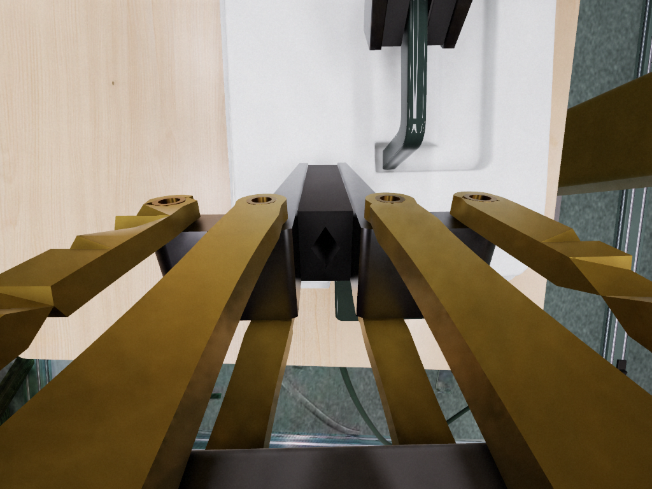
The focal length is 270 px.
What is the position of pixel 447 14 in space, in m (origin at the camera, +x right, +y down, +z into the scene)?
(0.043, -0.081, 0.095)

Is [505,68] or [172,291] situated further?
[505,68]

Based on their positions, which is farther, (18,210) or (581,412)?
(18,210)

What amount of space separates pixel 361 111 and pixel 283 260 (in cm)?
11.5

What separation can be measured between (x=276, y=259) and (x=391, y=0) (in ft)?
0.32

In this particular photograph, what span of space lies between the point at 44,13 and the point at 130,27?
0.08 meters

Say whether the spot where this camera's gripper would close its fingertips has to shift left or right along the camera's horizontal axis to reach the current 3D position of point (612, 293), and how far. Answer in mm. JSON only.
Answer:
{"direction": "right", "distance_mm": 32}

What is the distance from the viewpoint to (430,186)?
0.14m

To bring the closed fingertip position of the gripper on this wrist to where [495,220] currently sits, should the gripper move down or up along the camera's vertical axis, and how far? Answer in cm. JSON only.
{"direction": "down", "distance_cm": 2.3}

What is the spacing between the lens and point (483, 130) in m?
0.15

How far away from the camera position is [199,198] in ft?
0.93

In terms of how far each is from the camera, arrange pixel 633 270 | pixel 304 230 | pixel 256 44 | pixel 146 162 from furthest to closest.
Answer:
pixel 633 270, pixel 146 162, pixel 256 44, pixel 304 230

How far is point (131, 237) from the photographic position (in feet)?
0.12

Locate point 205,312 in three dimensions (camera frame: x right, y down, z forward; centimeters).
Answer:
(-1.0, 0.6, 2.3)

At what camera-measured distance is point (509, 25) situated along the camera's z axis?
0.449ft

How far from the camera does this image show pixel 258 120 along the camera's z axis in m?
0.14

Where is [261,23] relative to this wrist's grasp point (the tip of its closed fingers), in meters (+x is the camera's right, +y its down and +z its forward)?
(-0.031, -0.084, 0.007)

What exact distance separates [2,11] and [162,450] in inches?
18.30

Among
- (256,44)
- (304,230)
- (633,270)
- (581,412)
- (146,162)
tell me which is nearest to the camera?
(581,412)

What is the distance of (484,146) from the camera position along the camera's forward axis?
14.7 centimetres

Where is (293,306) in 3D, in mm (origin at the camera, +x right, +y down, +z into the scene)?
(-7, 14, 60)

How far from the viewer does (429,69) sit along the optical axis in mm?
138

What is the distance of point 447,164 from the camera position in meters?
0.15

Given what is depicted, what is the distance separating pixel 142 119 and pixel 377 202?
32.2 centimetres

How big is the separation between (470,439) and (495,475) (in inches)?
51.41

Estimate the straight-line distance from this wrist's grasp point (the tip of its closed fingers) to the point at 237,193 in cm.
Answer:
4.8

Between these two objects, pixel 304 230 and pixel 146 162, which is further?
pixel 146 162
